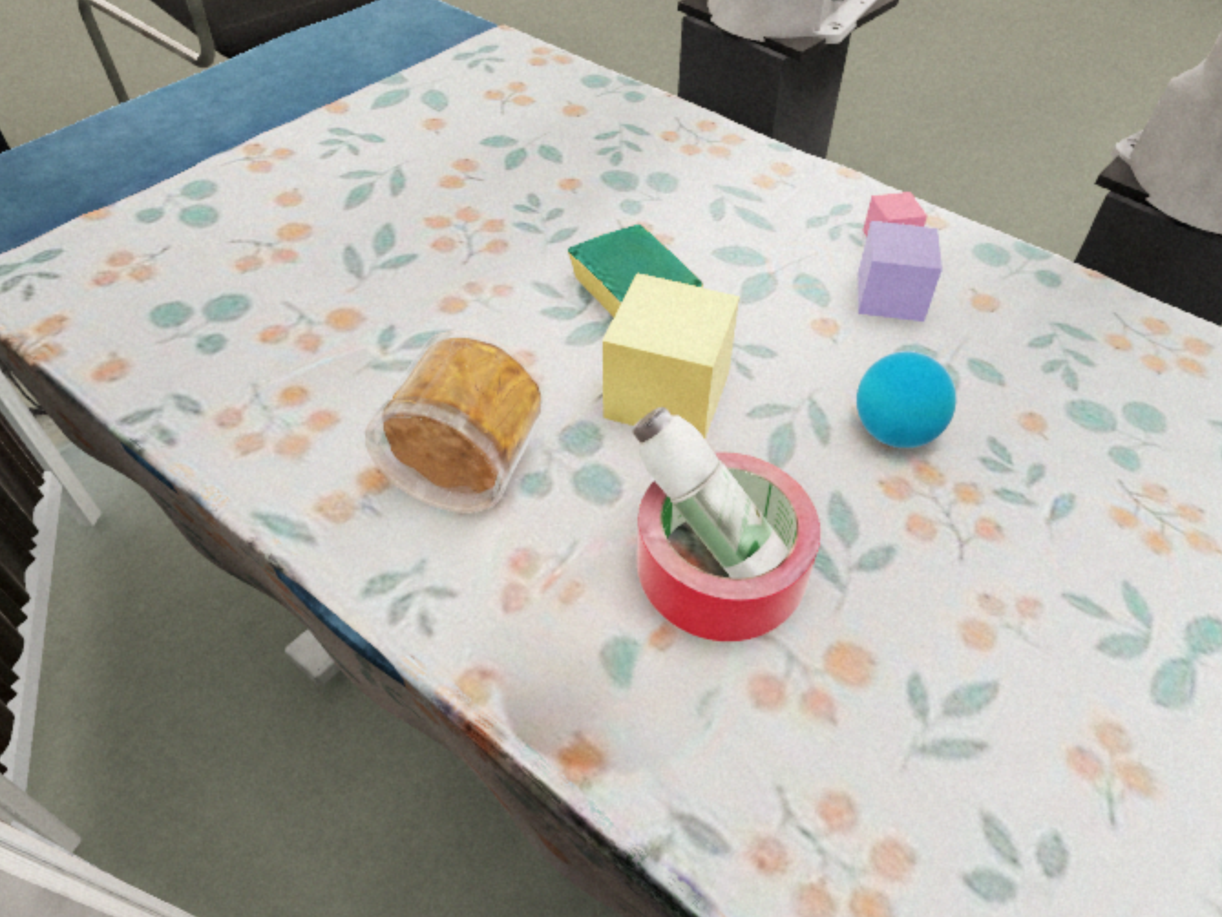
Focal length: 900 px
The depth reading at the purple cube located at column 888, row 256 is 647 millimetres.
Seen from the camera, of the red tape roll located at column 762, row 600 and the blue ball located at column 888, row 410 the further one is the blue ball.
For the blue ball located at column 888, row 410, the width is 61 millimetres.
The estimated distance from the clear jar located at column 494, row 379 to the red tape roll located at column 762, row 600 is 194 millimetres.
